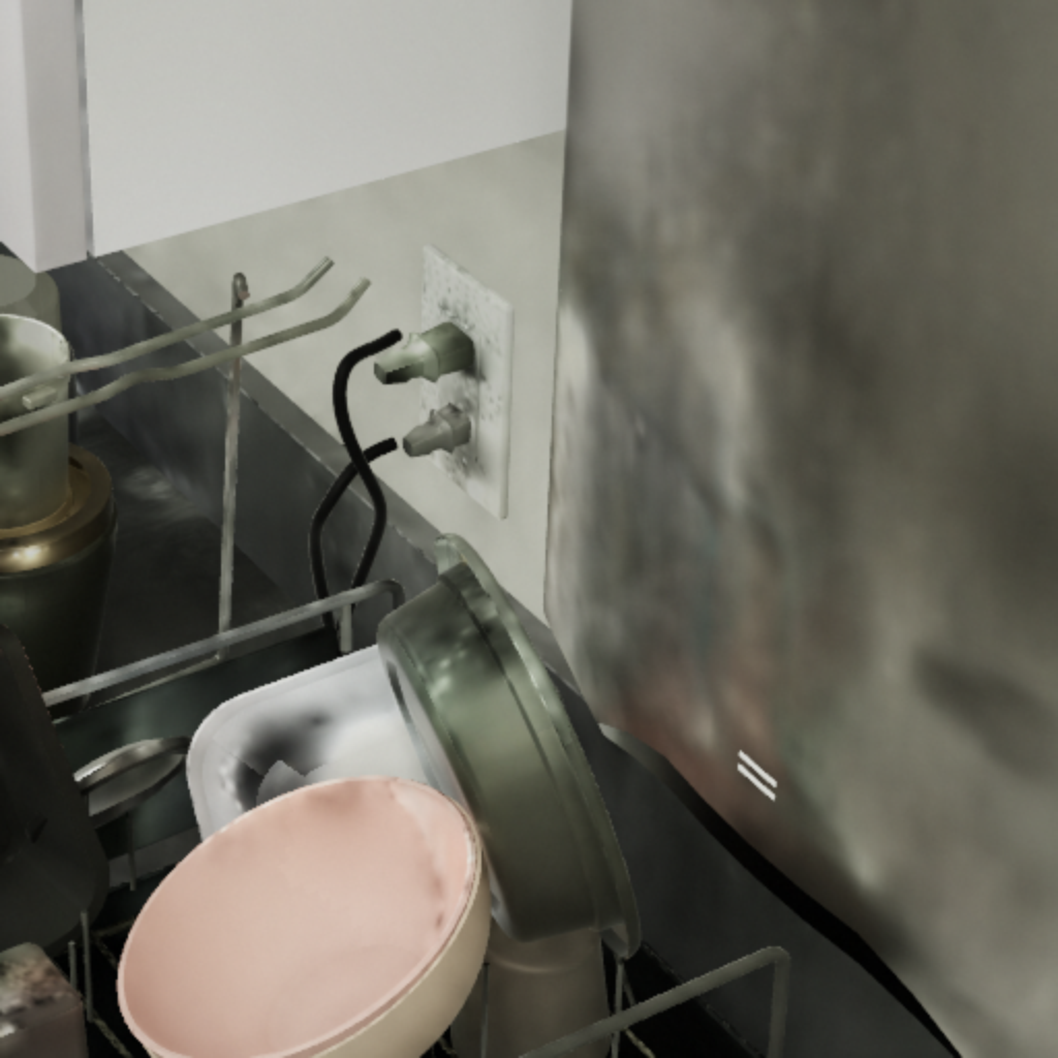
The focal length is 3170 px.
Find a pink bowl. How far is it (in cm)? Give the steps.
Location: (263, 955)
Endpoints: (134, 1033), (462, 814)
Size in pixels = sqrt((462 - 134)**2 + (1033 - 814)**2) = 394 px
Actual size ~ 14.8 cm
Depth = focal length * actual size / size in pixels = 3170 * 14.8 / 394 = 119.1 cm
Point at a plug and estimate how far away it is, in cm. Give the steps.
Location: (430, 434)
Endpoints: (418, 456), (462, 412)
Size in pixels = sqrt((462 - 418)**2 + (456 - 412)**2) = 62 px
Actual size ~ 3.0 cm
Depth = focal length * actual size / size in pixels = 3170 * 3.0 / 62 = 153.4 cm
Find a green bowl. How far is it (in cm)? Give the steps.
Location: (573, 868)
Endpoints: (426, 589), (577, 929)
Size in pixels = sqrt((577 - 426)**2 + (929 - 589)**2) = 372 px
Actual size ~ 14.3 cm
Depth = focal length * actual size / size in pixels = 3170 * 14.3 / 372 = 121.9 cm
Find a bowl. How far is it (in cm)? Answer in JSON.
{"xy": [420, 1007], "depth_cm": 114.5}
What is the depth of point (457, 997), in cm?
116.4
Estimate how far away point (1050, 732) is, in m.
0.850
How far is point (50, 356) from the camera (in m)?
1.523
